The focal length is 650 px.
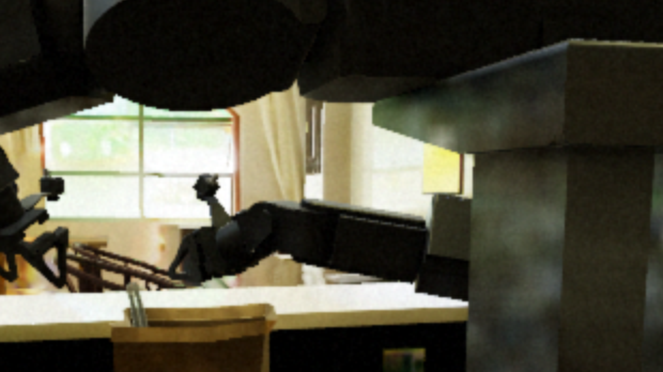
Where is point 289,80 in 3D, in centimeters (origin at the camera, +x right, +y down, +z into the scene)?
(-2.8, -6.1, 39.3)

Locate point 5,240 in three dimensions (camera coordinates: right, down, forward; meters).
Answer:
(-0.405, 0.067, 0.747)

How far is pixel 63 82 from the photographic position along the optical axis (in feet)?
1.17

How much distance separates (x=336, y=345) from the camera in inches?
51.40

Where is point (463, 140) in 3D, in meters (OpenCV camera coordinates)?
(0.061, -0.021, 0.332)

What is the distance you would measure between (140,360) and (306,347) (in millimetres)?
503

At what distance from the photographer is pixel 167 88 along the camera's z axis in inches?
14.94

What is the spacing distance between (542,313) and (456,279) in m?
0.47

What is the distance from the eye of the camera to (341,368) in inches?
51.52

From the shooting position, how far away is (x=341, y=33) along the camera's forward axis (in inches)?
13.57

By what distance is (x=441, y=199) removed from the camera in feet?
2.60

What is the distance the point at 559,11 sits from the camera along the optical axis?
37.9cm

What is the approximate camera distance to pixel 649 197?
29.0 centimetres

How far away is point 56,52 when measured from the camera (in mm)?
352

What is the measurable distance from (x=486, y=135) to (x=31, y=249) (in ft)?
2.02

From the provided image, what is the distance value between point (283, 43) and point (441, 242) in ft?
1.47
